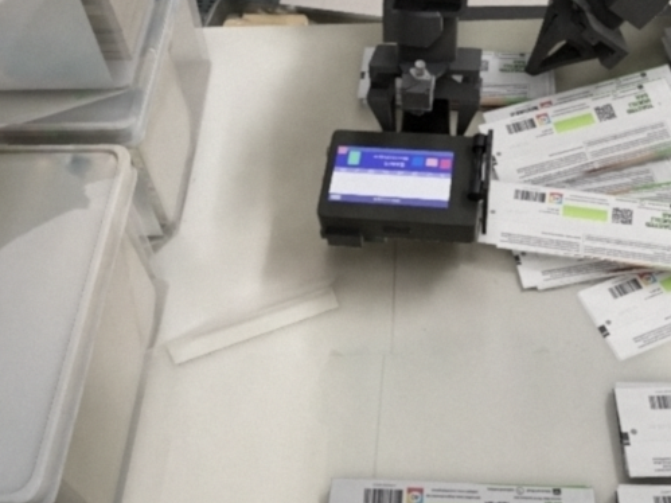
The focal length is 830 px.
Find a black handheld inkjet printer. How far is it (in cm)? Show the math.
Pixel: (406, 198)
Edge pixels: (323, 175), (491, 169)
Apparent size = √((491 - 323)² + (175 - 169)²) = 168 px
Actual size ≈ 15.4 cm
Depth = focal length · actual size / apparent size = 830 · 15.4 / 168 = 76.1 cm
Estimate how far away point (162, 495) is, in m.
0.682
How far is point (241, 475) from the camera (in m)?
0.689
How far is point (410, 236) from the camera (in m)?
0.741
